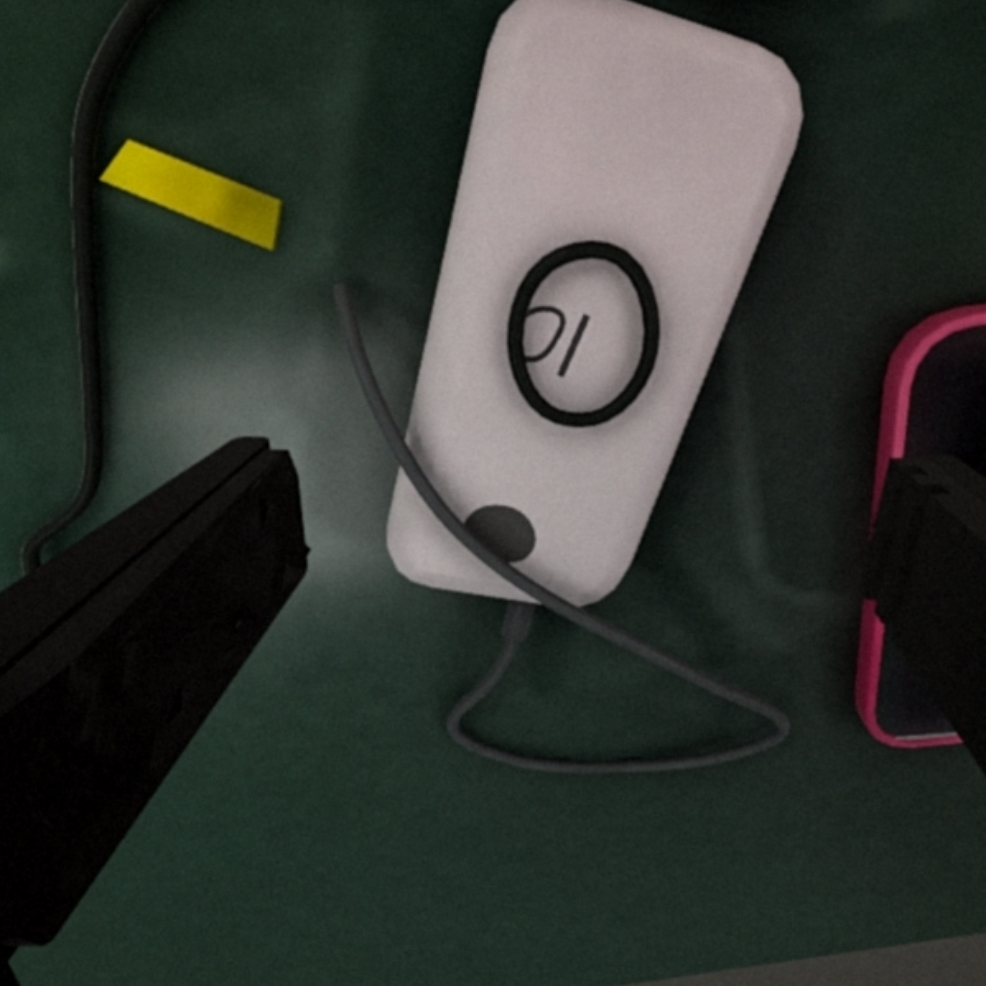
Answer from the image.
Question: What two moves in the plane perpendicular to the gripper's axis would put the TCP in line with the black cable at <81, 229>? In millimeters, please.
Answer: 130 mm to the left and 21 mm up.

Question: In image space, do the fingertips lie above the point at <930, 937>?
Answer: Yes.

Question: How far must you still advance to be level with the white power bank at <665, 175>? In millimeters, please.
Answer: ~94 mm.

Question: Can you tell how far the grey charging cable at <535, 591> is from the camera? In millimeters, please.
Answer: ~175 mm.

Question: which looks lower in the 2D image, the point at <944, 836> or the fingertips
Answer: The point at <944, 836>.

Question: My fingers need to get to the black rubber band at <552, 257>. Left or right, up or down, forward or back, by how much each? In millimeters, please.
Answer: 8 mm to the left, 17 mm up and 90 mm forward.

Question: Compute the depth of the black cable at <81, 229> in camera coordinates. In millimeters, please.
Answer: ~163 mm.

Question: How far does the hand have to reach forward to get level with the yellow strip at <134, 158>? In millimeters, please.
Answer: ~117 mm.

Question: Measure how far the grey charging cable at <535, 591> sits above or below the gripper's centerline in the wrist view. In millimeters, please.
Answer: 72 mm down.

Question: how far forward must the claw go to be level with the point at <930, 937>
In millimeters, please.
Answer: ~119 mm.

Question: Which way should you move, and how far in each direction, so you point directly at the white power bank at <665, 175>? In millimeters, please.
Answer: 18 mm to the right and 34 mm up.

